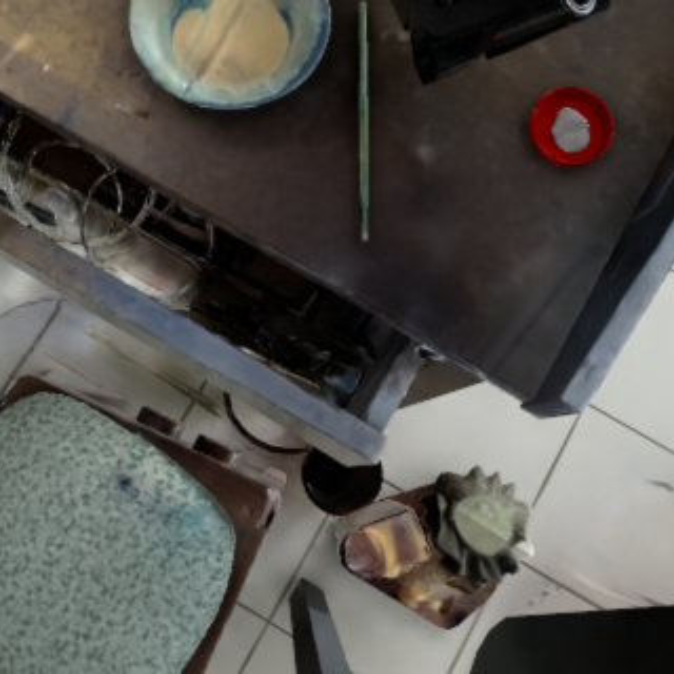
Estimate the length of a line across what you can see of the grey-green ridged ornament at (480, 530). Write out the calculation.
True size ≈ 16.4 cm
Edges: (464, 476), (497, 585)
Size in pixels = √((497 − 464)² + (585 − 476)²) = 114 px
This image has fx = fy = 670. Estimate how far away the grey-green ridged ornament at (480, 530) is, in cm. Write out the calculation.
Distance = focal length × true size / size in pixels = 670 × 16.4 / 114 = 96.4 cm
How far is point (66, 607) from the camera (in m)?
0.665
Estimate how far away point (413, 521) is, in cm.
97.4
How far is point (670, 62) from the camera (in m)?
0.437
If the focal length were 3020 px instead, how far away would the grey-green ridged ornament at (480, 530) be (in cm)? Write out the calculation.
Distance = focal length × true size / size in pixels = 3020 × 16.4 / 114 = 434.5 cm
